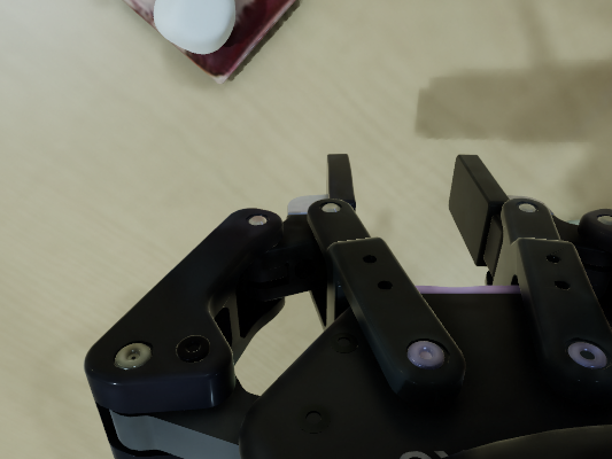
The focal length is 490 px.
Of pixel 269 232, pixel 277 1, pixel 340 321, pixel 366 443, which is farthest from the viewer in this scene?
pixel 277 1

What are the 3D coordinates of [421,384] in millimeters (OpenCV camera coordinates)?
(17, 23, 71)

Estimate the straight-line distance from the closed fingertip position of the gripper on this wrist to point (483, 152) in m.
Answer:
0.087

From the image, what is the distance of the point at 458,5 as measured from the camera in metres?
0.200

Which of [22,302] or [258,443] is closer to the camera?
[258,443]

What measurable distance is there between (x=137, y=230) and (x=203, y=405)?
0.644 ft

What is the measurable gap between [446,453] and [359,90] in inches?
7.06

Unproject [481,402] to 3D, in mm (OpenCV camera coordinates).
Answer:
(28, 27, 76)

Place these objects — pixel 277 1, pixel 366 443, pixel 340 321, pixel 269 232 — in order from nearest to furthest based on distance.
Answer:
pixel 366 443 < pixel 340 321 < pixel 269 232 < pixel 277 1

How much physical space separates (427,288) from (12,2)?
206 millimetres

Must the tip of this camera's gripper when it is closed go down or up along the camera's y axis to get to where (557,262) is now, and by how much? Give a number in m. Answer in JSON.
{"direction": "down", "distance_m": 0.025}

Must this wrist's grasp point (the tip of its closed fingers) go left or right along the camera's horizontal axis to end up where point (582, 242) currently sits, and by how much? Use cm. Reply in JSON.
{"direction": "right", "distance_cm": 3.7}

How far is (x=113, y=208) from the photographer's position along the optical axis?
0.255 m

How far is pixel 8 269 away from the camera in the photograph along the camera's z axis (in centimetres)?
27.7

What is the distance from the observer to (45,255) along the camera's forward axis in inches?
10.71

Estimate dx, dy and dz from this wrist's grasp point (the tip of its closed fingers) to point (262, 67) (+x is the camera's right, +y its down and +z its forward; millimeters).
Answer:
(-52, -53, 45)

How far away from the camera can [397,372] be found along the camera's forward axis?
7.3cm

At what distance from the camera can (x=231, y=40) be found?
20.3 centimetres

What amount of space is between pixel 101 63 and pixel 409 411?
202 mm

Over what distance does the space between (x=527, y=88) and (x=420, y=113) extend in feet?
0.160

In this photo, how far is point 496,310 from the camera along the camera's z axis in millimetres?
95

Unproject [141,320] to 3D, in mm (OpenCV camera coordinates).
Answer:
(-30, 16, 90)

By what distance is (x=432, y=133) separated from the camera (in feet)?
0.757

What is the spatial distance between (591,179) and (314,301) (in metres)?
0.187

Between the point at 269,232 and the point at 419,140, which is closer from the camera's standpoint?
the point at 269,232

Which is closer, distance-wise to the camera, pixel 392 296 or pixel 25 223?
pixel 392 296

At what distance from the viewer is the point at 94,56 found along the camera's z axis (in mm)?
215
